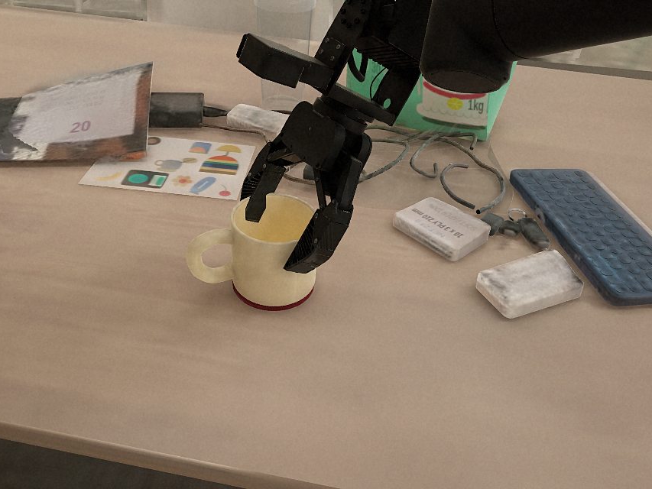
### Along the viewing direction, how far away is the cream mug @ (x=259, y=249)? A rough figure will do.
60 centimeters.

### Which has more distance from the camera: the colourful sticker sheet @ (x=209, y=169) or the small white block @ (x=501, y=286)?
The colourful sticker sheet.

### Find out if the point at (x=345, y=189) is farther than 36 centimeters from the camera
Return a boolean.
True

### Please report the distance between the lens and the blue keyboard @ (x=616, y=250). A rough figure will do.
75 centimeters.

